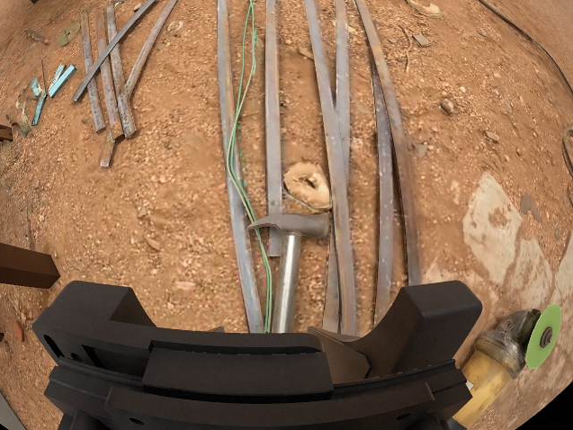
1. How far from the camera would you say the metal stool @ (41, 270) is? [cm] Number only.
24.7
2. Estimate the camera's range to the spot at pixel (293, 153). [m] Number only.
0.317
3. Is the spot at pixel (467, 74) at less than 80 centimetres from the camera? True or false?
True
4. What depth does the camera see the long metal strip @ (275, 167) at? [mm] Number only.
307
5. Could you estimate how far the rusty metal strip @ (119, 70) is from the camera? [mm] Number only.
314
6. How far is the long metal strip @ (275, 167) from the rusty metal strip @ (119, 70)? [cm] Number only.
30.4
